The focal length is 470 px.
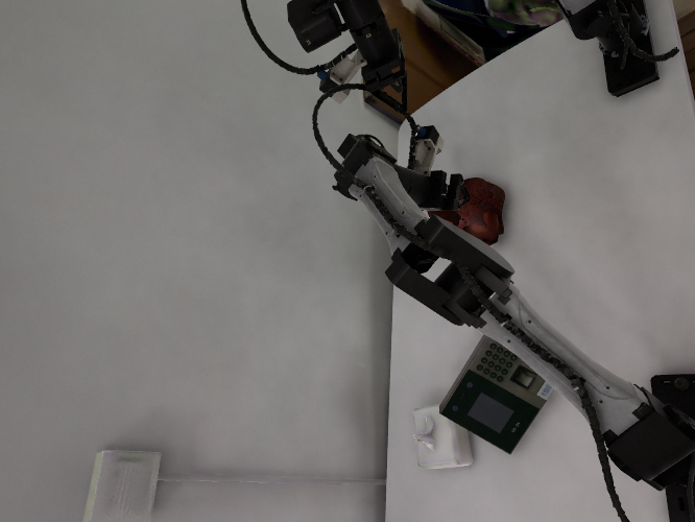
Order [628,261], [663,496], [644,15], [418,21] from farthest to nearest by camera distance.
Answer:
[418,21], [644,15], [628,261], [663,496]

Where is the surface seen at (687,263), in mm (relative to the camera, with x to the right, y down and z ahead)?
(478, 4, 665)

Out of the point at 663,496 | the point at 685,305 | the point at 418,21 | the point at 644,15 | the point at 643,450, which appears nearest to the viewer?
the point at 643,450

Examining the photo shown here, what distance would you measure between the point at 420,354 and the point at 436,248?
19.63 inches

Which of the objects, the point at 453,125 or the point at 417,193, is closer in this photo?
the point at 417,193

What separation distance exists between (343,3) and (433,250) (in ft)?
1.312

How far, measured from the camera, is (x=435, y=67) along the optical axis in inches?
72.53

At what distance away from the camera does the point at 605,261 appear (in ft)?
2.450

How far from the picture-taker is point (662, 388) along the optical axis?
62.1cm

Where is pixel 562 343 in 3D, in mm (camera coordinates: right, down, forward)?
(242, 93, 526)

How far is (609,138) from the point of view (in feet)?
2.624

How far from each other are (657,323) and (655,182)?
219 millimetres

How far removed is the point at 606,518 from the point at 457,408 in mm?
240

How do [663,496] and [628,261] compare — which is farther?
[628,261]

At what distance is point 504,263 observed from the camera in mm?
553

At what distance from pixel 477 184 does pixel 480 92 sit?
240 mm

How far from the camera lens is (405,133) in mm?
1206

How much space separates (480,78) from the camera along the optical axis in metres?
1.062

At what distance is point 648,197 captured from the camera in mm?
727

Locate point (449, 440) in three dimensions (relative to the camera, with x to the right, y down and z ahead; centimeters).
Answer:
(17.6, 30.9, 80.1)

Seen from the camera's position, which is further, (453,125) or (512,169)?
(453,125)

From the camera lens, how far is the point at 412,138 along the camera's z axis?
2.673 ft

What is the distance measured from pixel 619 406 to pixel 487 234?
431mm
